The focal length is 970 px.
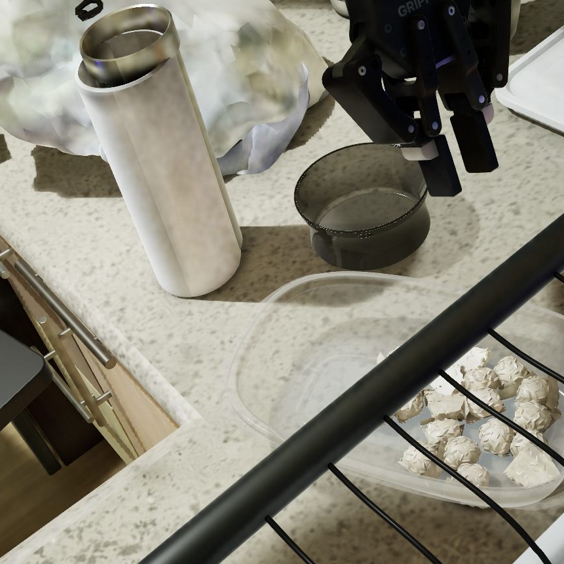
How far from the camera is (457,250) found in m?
0.76

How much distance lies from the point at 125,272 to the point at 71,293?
0.163 ft

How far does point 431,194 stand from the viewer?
591mm

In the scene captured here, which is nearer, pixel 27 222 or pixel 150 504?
pixel 150 504

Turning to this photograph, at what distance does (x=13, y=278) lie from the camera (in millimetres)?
1417

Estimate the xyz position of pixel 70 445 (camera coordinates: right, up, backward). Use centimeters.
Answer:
(-38.5, -29.7, -176.5)

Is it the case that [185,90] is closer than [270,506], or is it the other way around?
[270,506]

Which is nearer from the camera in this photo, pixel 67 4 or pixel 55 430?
pixel 67 4

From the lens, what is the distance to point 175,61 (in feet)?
2.24

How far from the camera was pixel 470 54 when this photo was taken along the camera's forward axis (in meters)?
0.56

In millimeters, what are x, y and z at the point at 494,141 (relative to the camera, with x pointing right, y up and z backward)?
(184, 121, -846)

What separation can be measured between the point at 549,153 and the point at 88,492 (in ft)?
3.99

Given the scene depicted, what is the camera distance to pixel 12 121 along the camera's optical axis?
85.5 cm

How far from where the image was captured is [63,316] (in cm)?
92.5

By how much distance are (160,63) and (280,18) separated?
0.29 meters

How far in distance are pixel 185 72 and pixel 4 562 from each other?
0.36 m

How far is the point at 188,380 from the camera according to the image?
0.73m
